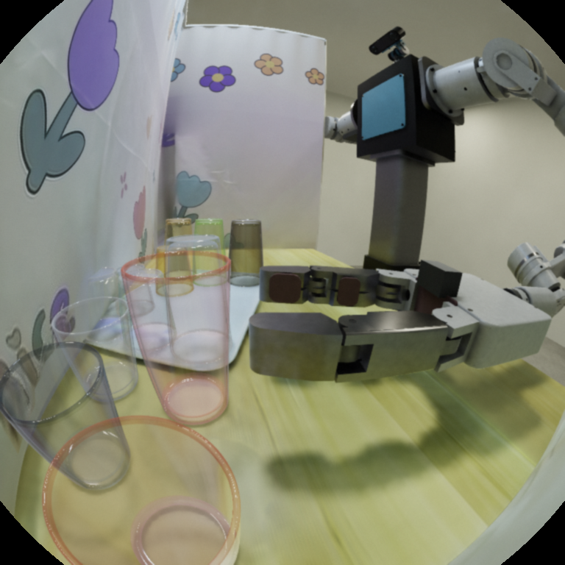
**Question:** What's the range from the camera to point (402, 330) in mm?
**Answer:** 131

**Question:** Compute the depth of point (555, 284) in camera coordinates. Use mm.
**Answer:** 211

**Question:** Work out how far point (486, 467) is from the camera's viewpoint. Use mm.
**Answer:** 115

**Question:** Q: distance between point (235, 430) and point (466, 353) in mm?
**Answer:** 199

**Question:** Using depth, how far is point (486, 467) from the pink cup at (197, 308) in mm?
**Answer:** 273

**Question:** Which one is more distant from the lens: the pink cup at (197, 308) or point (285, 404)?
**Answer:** point (285, 404)

